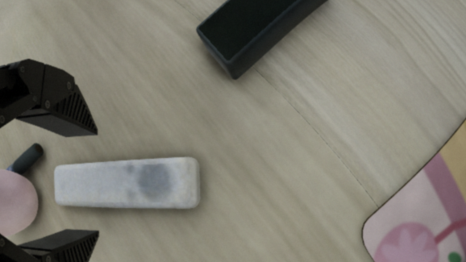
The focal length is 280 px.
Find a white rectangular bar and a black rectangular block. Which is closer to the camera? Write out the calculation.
White rectangular bar: pixel (157, 192), depth: about 21.5 cm
Black rectangular block: pixel (279, 14), depth: about 17.3 cm
Compare the depths: 17.3 < 21.5
Closer to the camera: black rectangular block
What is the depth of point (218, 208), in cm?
21.4
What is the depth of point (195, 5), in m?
0.23
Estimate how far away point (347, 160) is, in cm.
18.5
